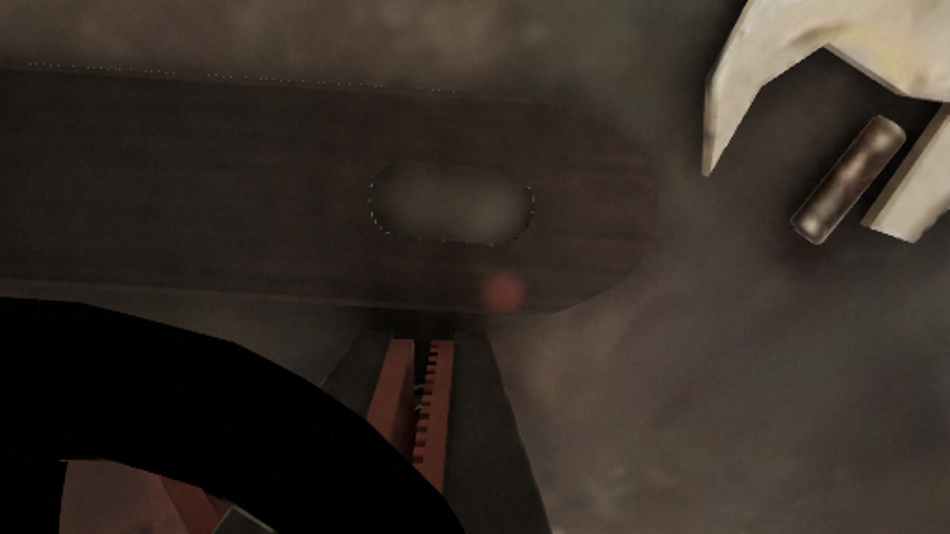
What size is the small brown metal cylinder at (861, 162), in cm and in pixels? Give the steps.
Actual span ≈ 1.9 cm
Endpoints: (802, 235), (894, 123)
Apparent span = √((894 − 802)² + (235 − 123)²) = 145 px
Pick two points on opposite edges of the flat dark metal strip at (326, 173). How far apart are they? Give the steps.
Actual span ≈ 3.0 cm
Endpoints: (318, 303), (332, 83)
Apparent span = √((332 − 318)² + (303 − 83)²) = 220 px
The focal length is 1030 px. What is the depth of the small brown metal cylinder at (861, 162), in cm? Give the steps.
Distance from the camera = focal length × actual span / apparent span = 1030 × 1.9 / 145 = 13.5 cm
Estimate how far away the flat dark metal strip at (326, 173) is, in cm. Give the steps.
Distance from the camera = focal length × actual span / apparent span = 1030 × 3.0 / 220 = 14.0 cm
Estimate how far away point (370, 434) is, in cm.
1.8
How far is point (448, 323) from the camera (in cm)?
14.4
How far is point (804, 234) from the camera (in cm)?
13.8
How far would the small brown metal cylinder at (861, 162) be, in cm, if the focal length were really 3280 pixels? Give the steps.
Distance from the camera = focal length × actual span / apparent span = 3280 × 1.9 / 145 = 43.0 cm
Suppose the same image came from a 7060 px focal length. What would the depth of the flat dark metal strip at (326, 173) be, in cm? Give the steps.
Distance from the camera = focal length × actual span / apparent span = 7060 × 3.0 / 220 = 96.3 cm
